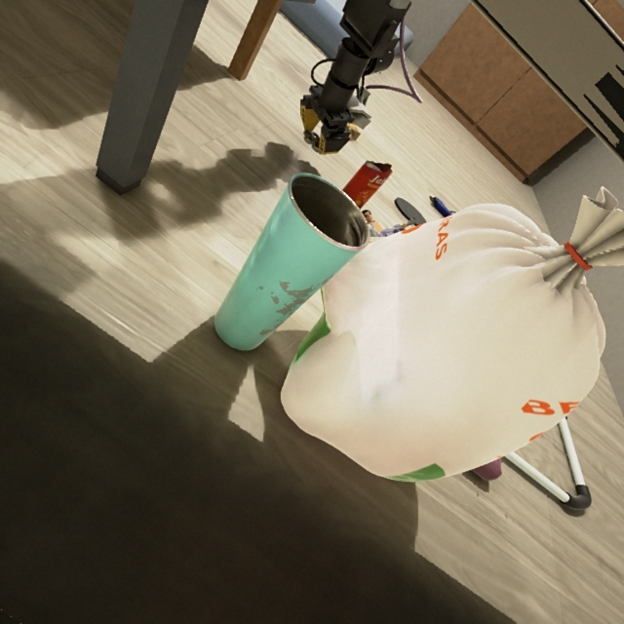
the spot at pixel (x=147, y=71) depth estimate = 38.2 centimetres
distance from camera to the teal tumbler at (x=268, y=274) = 36.3 centimetres
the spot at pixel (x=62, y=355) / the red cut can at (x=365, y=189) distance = 61.4 centimetres
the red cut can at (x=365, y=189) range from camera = 76.9 centimetres
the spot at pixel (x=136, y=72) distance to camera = 38.6 centimetres
